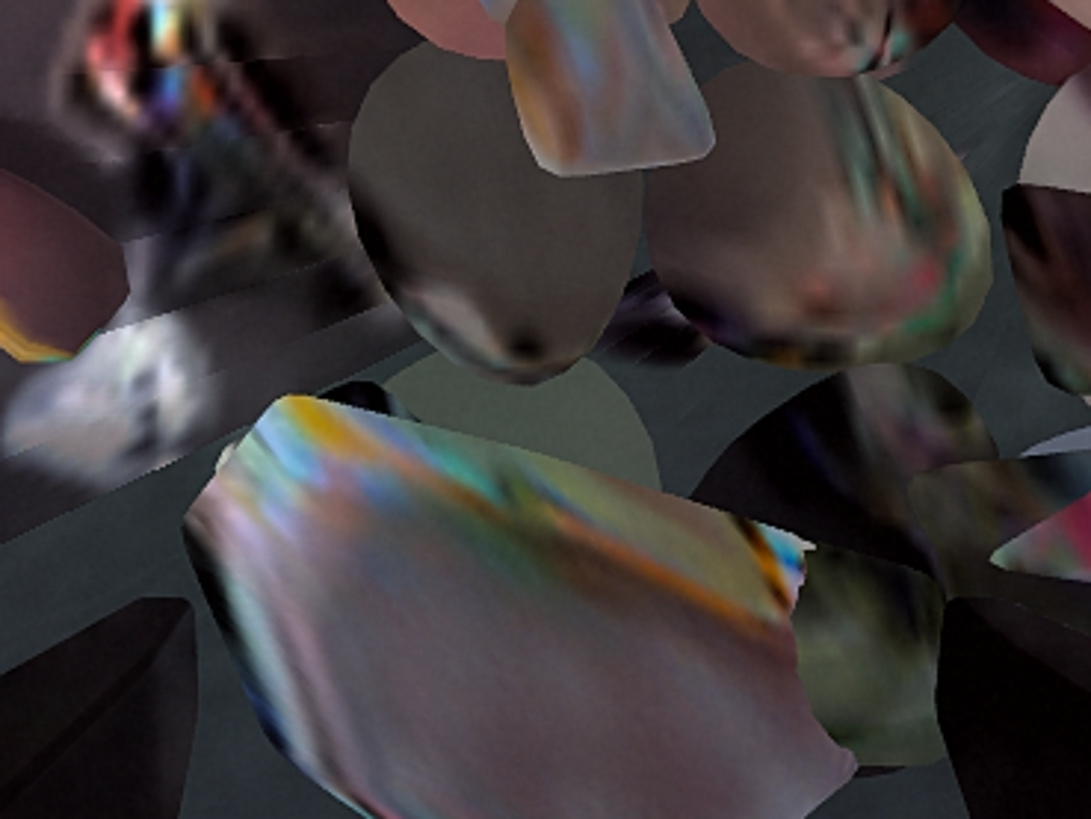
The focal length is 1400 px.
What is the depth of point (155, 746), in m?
0.09
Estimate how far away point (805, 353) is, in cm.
12.2
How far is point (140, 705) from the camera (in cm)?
8.9
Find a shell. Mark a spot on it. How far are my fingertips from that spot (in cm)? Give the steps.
Where the fingertips would meet: pixel (571, 664), depth ~ 10.8 cm
Shell: pixel (643, 666), depth ~ 10.8 cm
Forward = object depth - fingertip depth = 10.8 - 10.8 = 0.0 cm
Right of the fingertips ~ 0.5 cm
Down from the fingertips ~ 0.0 cm
Total distance = sqrt(forward**2 + right**2 + down**2) = sqrt(0.0**2 + 0.5**2 + 0.0**2) = 0.5 cm
